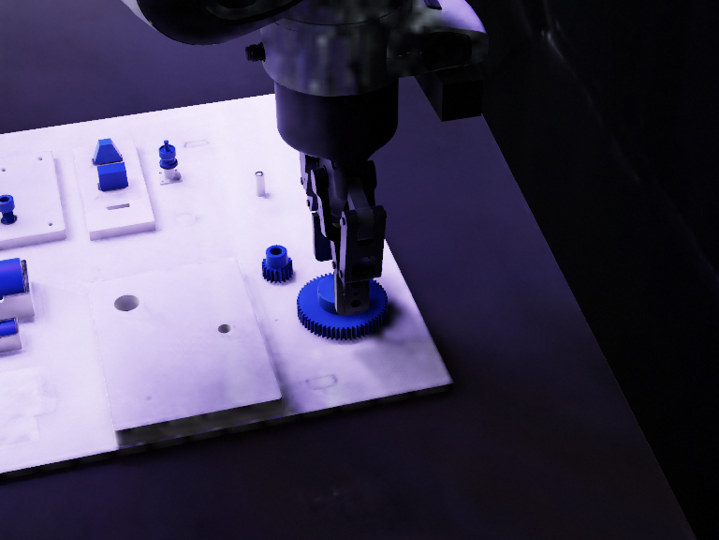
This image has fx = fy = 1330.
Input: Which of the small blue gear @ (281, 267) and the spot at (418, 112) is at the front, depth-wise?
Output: The small blue gear @ (281, 267).
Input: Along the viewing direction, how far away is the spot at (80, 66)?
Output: 1198 millimeters.
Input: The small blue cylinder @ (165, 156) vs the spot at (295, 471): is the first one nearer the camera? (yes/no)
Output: No.
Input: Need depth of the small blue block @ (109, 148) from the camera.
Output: 1041 millimeters.
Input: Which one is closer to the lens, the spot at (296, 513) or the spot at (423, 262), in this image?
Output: The spot at (296, 513).
